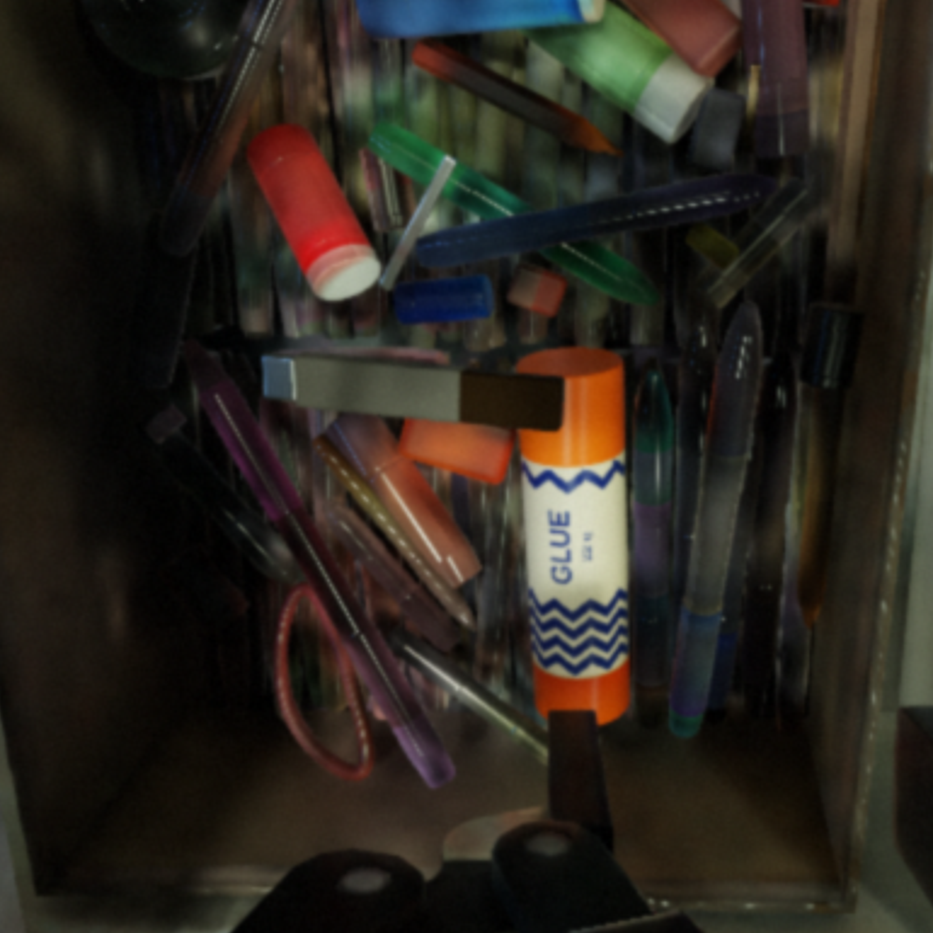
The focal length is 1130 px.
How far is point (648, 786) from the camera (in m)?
0.30
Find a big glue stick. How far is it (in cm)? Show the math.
Pixel: (592, 546)
Edge pixels: (526, 537), (627, 534)
Apparent span = sqrt((627 - 526)^2 + (537 - 534)^2) = 101 px
True span ≈ 2.5 cm
Depth = focal length * true span / apparent span = 1130 * 2.5 / 101 = 28.0 cm
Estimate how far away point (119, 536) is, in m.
0.30
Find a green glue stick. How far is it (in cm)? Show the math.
Pixel: (643, 66)
Edge pixels: (596, 87), (642, 26)
Apparent span = sqrt((642 - 596)^2 + (87 - 26)^2) = 76 px
True span ≈ 1.6 cm
Depth = focal length * true span / apparent span = 1130 * 1.6 / 76 = 23.8 cm
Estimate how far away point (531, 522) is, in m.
0.28
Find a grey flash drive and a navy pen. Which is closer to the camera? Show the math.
Grey flash drive: at (357, 391), depth ≈ 26.2 cm
Navy pen: at (643, 214), depth ≈ 23.7 cm
Depths: 23.7 < 26.2
Answer: navy pen
